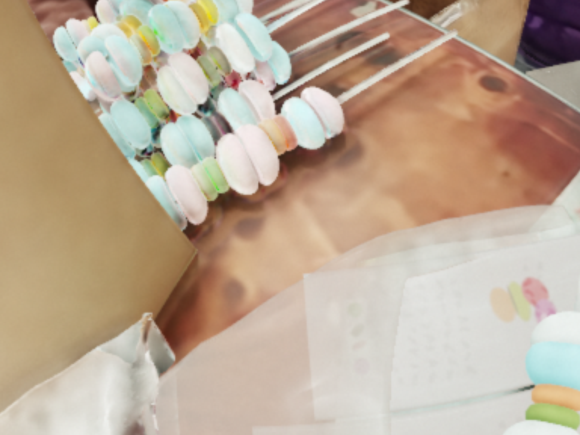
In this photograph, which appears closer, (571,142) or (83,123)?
(83,123)

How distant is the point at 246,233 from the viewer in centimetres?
17.9

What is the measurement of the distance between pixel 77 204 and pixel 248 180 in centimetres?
7.5

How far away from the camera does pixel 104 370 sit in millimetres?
118

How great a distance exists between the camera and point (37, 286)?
0.356ft

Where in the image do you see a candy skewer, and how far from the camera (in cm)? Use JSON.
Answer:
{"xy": [210, 9], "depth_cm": 19.0}

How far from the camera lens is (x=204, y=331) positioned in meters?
0.159

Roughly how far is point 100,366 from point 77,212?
0.156 ft

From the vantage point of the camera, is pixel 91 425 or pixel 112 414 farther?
pixel 112 414

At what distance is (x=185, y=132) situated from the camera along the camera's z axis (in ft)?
0.608

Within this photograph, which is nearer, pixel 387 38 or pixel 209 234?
pixel 209 234

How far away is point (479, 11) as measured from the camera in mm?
569

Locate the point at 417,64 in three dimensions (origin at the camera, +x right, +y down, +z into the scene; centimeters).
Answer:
(7.0, -8.6, 21.6)

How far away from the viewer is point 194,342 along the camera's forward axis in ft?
0.518

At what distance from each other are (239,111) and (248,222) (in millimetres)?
52

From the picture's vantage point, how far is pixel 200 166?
176mm

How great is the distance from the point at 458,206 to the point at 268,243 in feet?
0.266

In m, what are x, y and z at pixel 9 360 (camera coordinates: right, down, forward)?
(-0.086, 0.044, 0.104)
